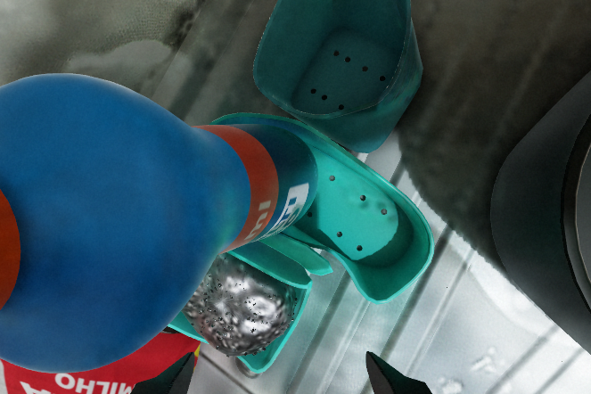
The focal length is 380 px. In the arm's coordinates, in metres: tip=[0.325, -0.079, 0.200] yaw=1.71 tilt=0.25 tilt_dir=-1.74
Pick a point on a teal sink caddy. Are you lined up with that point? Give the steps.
Teal sink caddy: at (333, 2)
Spot straight below the gripper: (316, 282)
Offset right in the image ≈ 0.017 m
Offset up in the image ≈ 0.196 m
Image right, in the arm's axes = (cos(yaw), sin(yaw)) = (cos(1.71), sin(1.71)) = (-0.139, 0.990)
Image up, in the arm's axes = (-sin(yaw), cos(yaw)) = (-0.990, -0.139)
Move = offset right · image right + offset up · image up = 0.017 · (-0.139, 0.990) + 0.196 · (-0.990, -0.139) = (-0.196, -0.010) m
Target = tip + move = (0.325, -0.079) + (-0.196, -0.010) = (0.129, -0.089) m
Length of the move = √((-0.196)² + (-0.010)²) = 0.196 m
Lined up (within 0.02 m)? 0.196 ≥ 0.02, so no
